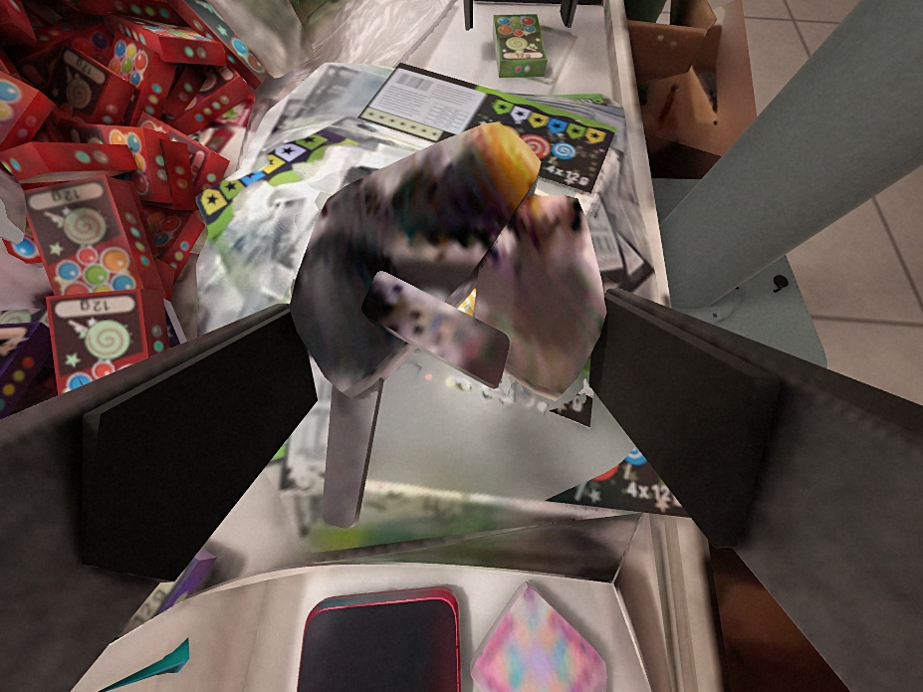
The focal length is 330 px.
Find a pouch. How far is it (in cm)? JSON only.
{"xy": [453, 114], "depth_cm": 26.0}
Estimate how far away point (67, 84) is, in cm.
24.8
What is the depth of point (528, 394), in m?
0.19
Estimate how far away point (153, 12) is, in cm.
27.2
